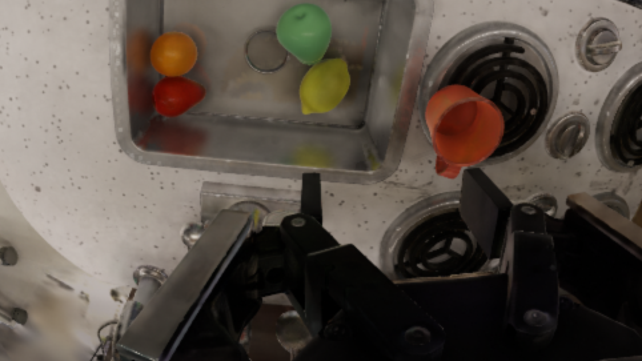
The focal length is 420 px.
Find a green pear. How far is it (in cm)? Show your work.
Position in the image: (299, 24)
Endpoints: (283, 12), (327, 48)
Apparent span = sqrt((327 - 283)^2 + (48 - 12)^2) = 57 px
Physical span ≈ 4.8 cm
Depth = focal length * physical span / apparent span = 420 * 4.8 / 57 = 35.4 cm
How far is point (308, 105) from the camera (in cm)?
37.4
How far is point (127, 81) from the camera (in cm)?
31.2
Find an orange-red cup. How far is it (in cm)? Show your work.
Position in the image: (473, 123)
Endpoints: (458, 85), (473, 164)
Apparent span = sqrt((473 - 458)^2 + (164 - 85)^2) = 80 px
Physical span ≈ 6.2 cm
Depth = focal length * physical span / apparent span = 420 * 6.2 / 80 = 32.5 cm
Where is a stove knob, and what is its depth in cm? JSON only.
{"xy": [574, 139], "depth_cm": 35.5}
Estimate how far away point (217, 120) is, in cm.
39.8
